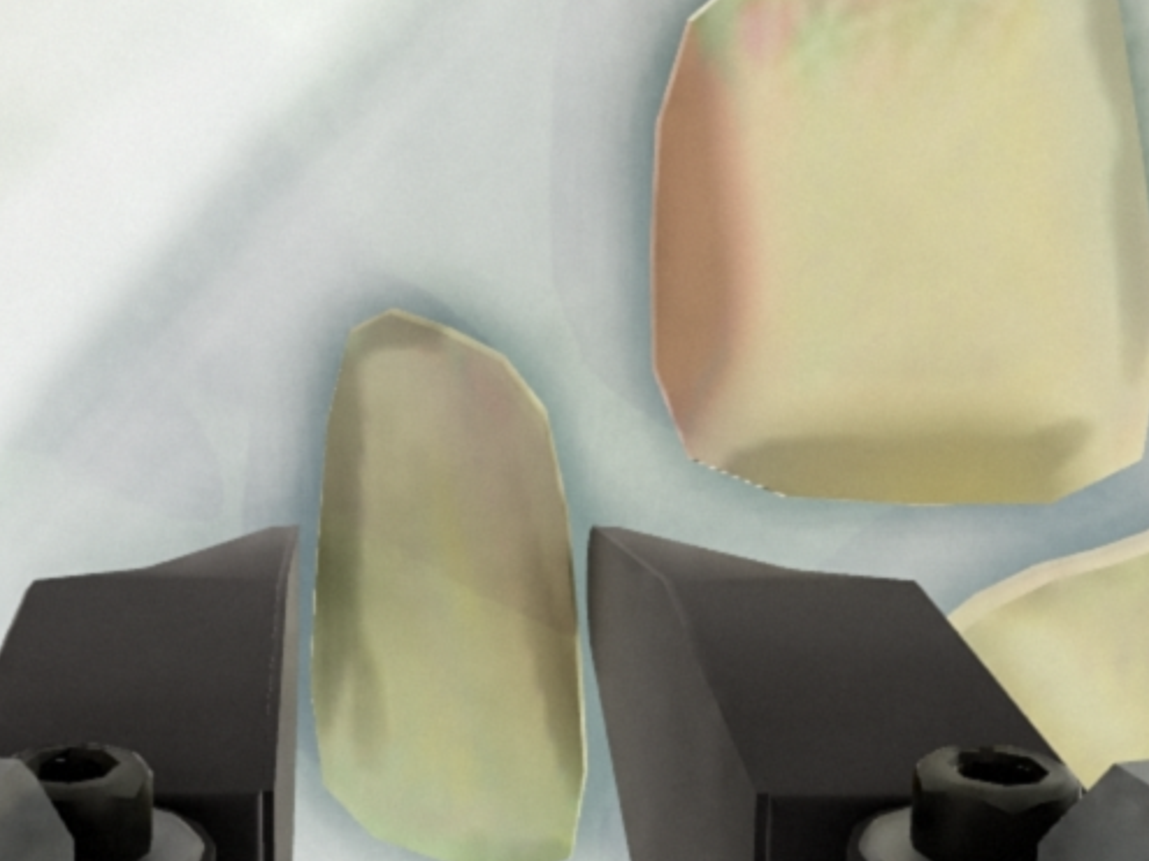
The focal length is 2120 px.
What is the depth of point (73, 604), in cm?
9.9
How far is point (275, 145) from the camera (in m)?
0.14
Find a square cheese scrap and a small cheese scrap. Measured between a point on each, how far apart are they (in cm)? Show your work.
Square cheese scrap: pixel (880, 251), depth ≈ 13.0 cm
Small cheese scrap: pixel (481, 521), depth ≈ 13.5 cm
Difference in the image plane ≈ 2.9 cm
Depth difference = 13.5 - 13.0 = 0.5 cm
Straight-line distance = √(difference in the image plane² + depth difference²) = √(2.9² + 0.5²) = 2.9 cm
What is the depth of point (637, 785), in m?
0.11
